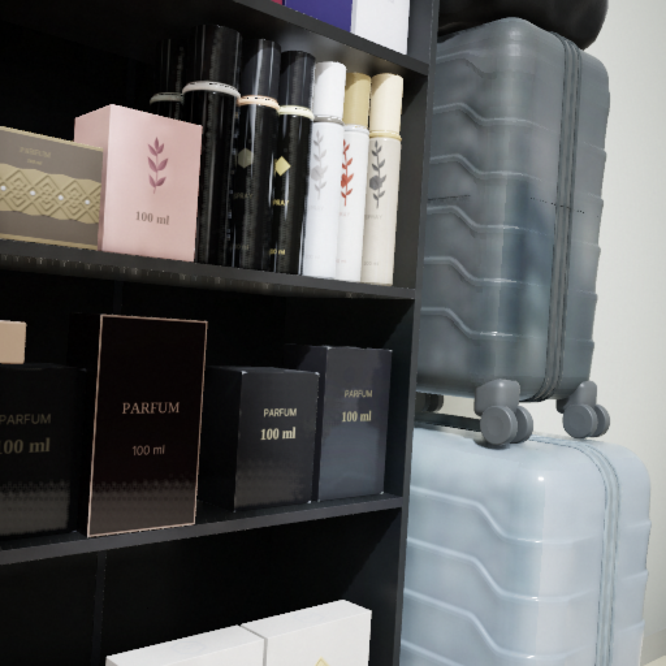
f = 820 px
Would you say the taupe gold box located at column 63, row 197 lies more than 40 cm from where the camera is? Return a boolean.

True

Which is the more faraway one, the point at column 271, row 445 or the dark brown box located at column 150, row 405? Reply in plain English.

Farther: the point at column 271, row 445

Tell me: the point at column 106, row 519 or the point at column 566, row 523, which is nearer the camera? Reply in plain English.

The point at column 106, row 519 sits closer.

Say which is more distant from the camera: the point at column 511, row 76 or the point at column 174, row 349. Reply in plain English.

It would be the point at column 511, row 76.

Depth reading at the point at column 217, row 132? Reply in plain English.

83.3 cm, roughly.

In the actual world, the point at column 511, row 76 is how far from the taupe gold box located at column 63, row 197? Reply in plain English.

It's about 57.7 cm.

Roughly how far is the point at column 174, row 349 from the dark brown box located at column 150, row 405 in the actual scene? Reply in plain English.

Looks like 5.8 cm.

